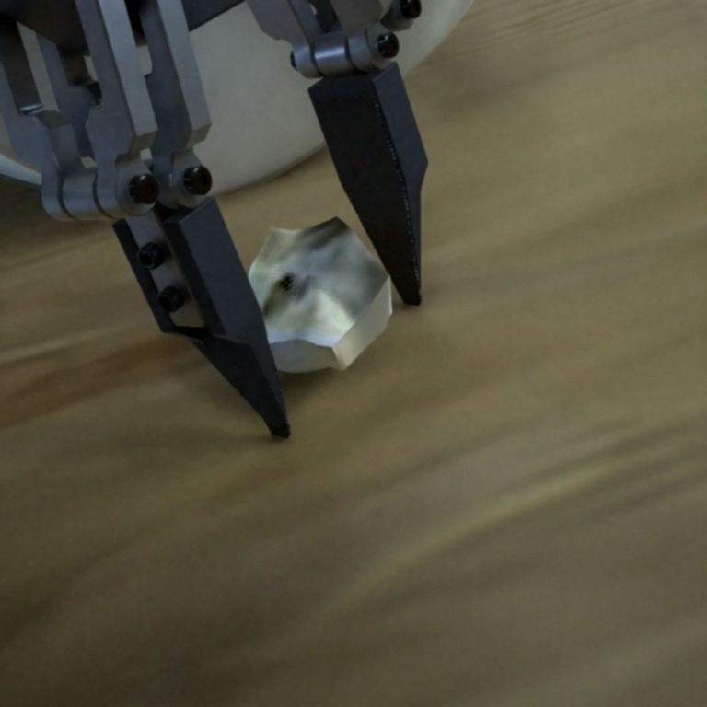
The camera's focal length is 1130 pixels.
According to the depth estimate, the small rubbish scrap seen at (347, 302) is 25.3 centimeters from the camera.
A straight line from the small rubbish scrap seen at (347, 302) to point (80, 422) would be 7.6 centimeters long.
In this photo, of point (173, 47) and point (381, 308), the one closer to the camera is point (173, 47).
